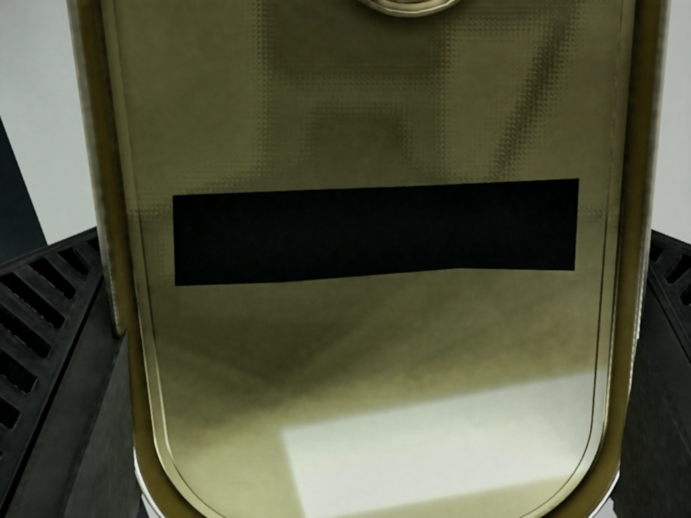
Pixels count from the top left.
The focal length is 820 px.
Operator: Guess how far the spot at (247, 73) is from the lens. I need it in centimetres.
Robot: 8.1 centimetres
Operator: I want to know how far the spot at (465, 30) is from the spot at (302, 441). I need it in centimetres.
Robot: 4.8 centimetres
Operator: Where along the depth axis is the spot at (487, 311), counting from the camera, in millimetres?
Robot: 89 millimetres
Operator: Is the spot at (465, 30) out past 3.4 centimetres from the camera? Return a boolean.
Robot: true
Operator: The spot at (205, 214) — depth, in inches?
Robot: 3.4 inches
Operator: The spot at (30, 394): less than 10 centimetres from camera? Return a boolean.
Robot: true
